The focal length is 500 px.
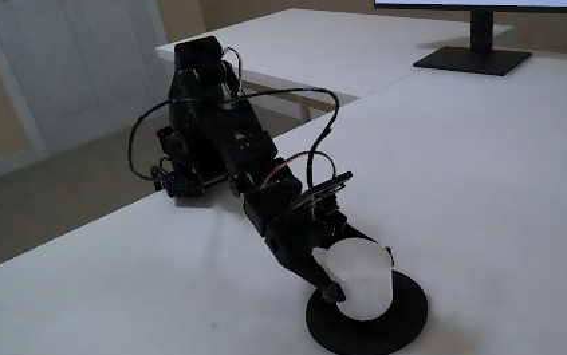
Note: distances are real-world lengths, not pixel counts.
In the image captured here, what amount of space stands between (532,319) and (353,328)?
0.17m

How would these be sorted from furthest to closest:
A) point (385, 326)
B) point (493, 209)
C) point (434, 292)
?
point (493, 209) > point (434, 292) > point (385, 326)

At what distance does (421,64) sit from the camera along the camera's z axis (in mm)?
1111

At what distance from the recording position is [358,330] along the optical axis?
465 mm

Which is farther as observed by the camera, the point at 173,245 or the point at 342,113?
the point at 342,113

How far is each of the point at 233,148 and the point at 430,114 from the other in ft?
1.57

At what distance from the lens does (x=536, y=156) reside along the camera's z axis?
0.69m

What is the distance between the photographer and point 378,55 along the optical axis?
1257 millimetres

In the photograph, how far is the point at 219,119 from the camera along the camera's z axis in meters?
0.55

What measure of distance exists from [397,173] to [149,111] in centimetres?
36.2

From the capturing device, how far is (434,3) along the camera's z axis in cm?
110.6

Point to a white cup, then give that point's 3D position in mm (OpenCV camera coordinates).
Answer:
[362, 268], at (80, 92, 503)

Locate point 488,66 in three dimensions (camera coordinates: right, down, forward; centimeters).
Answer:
(43.6, -23.7, 102.3)

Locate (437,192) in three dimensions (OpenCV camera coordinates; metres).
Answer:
(0.207, 0.020, 0.653)

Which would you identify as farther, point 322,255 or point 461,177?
point 461,177

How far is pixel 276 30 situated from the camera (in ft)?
5.63

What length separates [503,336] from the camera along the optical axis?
0.43m

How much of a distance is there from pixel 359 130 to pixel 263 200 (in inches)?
16.22
